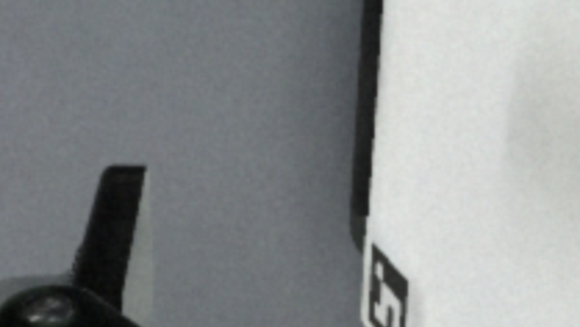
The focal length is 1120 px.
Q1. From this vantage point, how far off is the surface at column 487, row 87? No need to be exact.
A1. Maybe 19 centimetres.

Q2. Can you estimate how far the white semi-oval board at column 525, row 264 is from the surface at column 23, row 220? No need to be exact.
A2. My estimate is 16 centimetres.

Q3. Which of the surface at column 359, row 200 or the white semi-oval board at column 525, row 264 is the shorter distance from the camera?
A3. The white semi-oval board at column 525, row 264, it seems.

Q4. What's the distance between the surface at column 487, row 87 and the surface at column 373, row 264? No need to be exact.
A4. Around 7 centimetres.

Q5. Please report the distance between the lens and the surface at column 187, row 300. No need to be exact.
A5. Maybe 29 centimetres.

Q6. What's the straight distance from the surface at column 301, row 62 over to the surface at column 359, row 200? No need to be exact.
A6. It comes to 3 centimetres.

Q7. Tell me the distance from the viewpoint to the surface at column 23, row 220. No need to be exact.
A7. It's about 31 centimetres away.

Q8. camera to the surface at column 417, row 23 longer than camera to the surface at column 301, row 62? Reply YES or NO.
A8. NO

